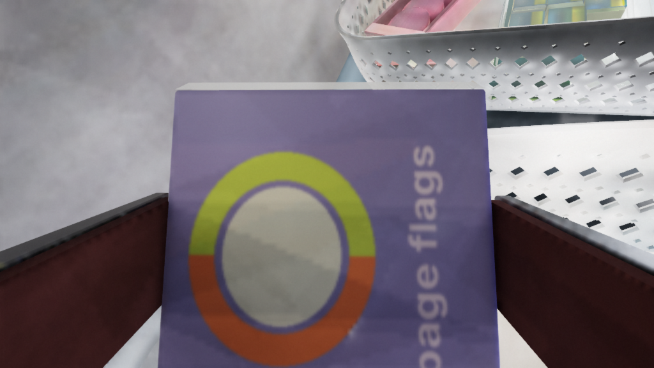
Which is further into the scene, pixel <583, 50> or pixel <326, 165>?
pixel <583, 50>
does pixel <580, 181> sit closer to the lens than pixel <386, 237> does
Yes or no?
no
Along the viewing direction, how far away is pixel <621, 221>? No need to be exact.
around 5 inches
Camera distance of pixel <520, 87>? No need to be exact.
around 6 inches
For this image, is pixel <302, 214> less than 4 inches away from the camera? Yes or no?
yes
How far is pixel <520, 87> away from pixel <326, 165>? No need to be exact.
around 6 inches
